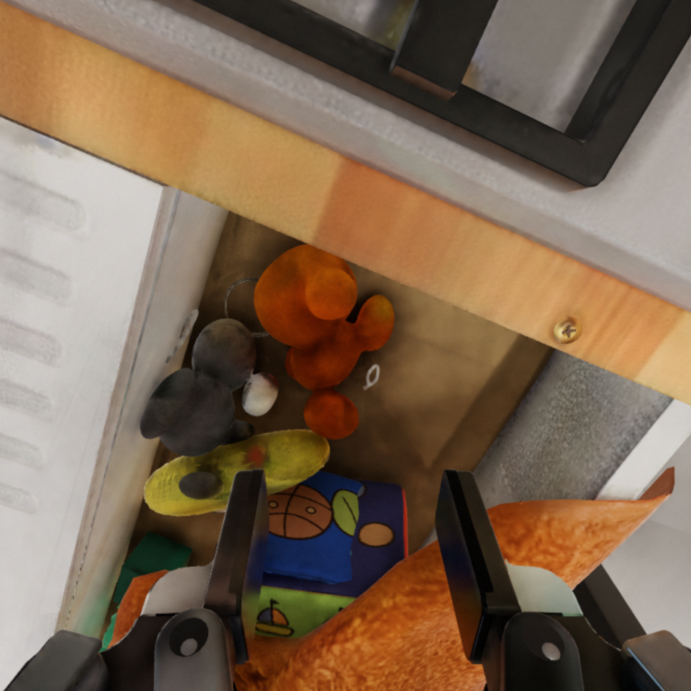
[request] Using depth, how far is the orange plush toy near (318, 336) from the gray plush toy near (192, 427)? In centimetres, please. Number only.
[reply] 6.1
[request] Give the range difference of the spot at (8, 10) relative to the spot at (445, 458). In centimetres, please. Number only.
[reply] -13.6
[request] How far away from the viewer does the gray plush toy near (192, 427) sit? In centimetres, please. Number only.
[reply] 18.1
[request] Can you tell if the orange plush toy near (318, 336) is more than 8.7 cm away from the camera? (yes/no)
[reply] Yes.
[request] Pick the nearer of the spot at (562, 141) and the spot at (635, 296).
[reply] spot at (562, 141)
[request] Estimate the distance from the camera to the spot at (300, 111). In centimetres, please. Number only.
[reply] 9.3
